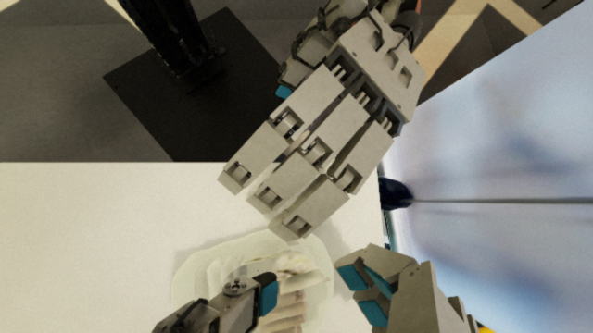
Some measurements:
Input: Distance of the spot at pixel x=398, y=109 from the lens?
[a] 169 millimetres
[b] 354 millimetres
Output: a
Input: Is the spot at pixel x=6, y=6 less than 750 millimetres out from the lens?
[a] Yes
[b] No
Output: b
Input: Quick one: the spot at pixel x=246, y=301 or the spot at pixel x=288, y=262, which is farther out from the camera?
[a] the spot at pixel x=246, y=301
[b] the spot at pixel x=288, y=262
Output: b
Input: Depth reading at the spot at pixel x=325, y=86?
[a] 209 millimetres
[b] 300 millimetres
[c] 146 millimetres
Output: c
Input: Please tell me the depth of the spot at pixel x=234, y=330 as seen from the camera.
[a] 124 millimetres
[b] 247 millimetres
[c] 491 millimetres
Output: a
